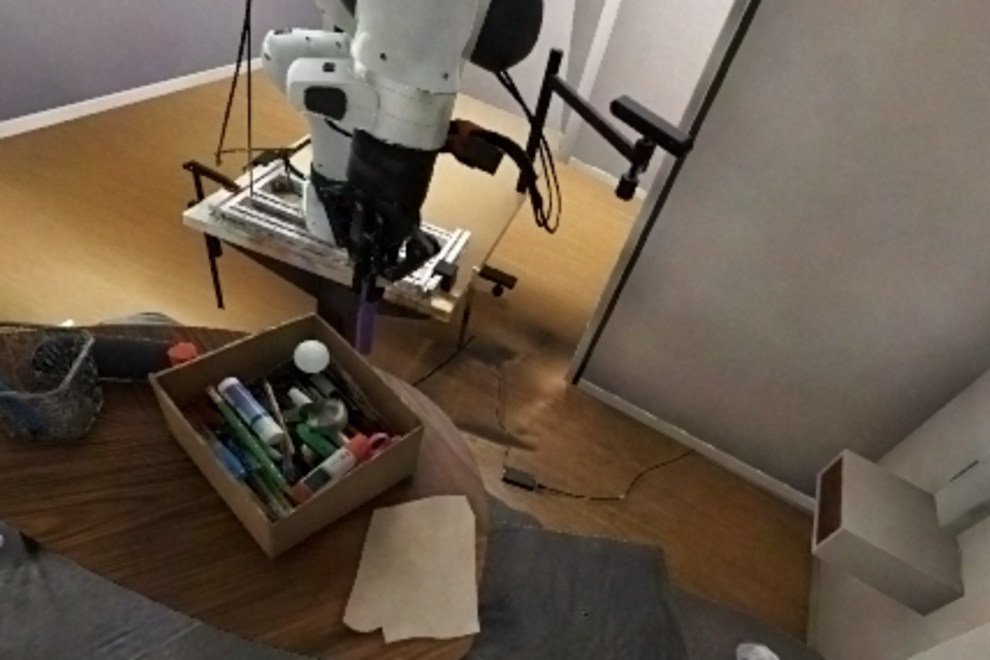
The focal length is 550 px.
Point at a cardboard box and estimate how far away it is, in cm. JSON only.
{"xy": [260, 360], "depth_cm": 71.0}
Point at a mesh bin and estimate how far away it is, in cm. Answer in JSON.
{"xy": [82, 404], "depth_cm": 61.8}
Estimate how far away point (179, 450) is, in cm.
66.7
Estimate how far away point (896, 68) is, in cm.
132.5
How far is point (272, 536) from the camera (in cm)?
56.2
